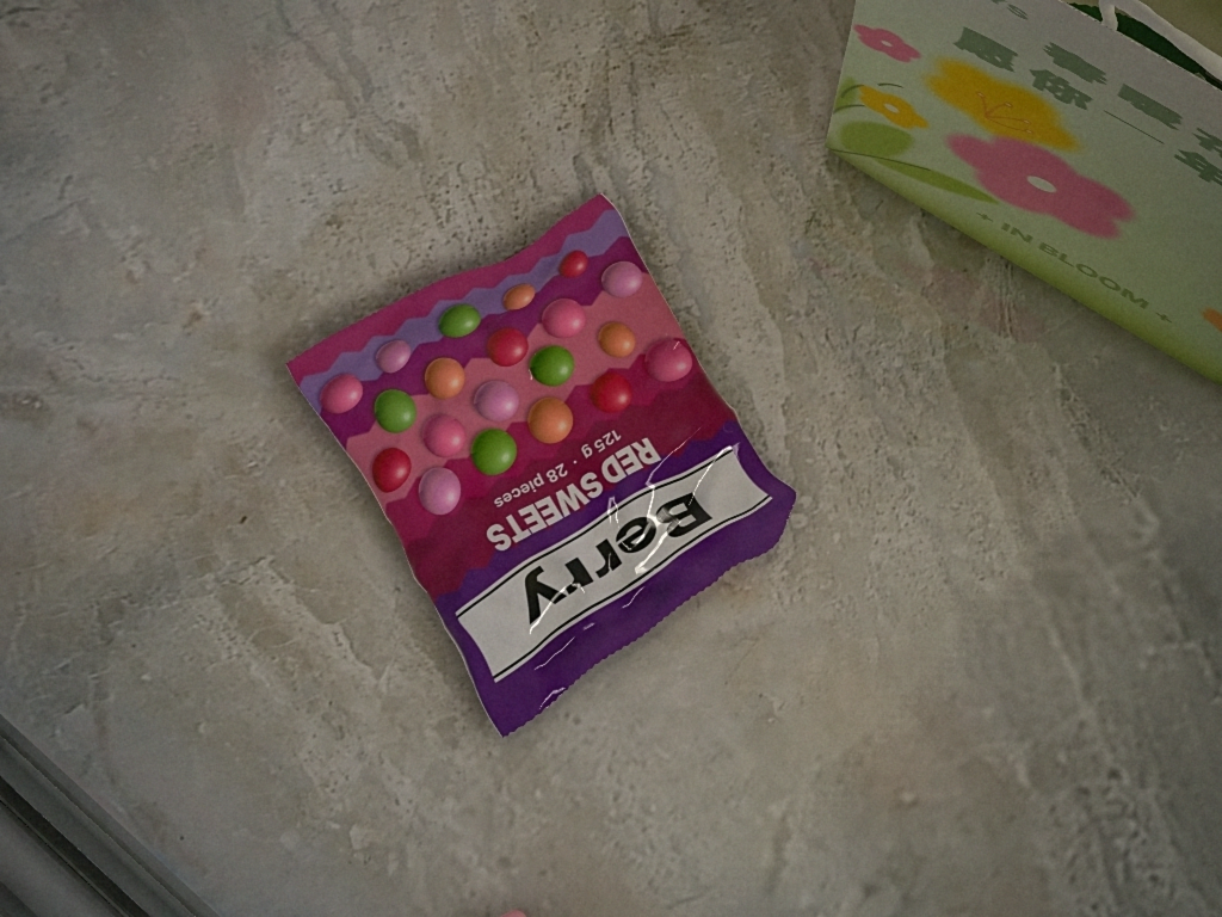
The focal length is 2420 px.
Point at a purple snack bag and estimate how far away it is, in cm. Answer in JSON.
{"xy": [451, 414], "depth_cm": 86.2}
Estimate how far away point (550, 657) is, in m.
0.86
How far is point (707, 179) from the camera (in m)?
0.91
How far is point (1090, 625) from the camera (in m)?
0.88
